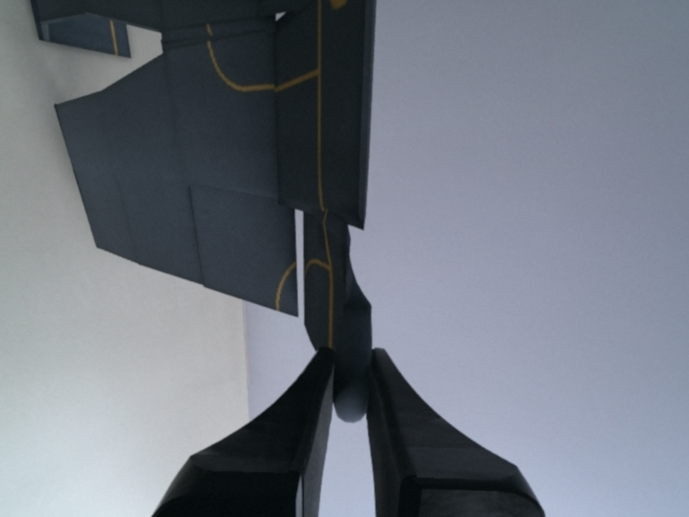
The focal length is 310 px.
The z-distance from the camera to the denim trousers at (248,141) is 17.6 cm.
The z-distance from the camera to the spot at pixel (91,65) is 35.2 cm.
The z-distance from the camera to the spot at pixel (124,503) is 47.4 cm.
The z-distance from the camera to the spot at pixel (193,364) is 53.0 cm.
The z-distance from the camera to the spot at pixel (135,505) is 48.9 cm.
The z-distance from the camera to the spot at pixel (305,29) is 12.6 cm.
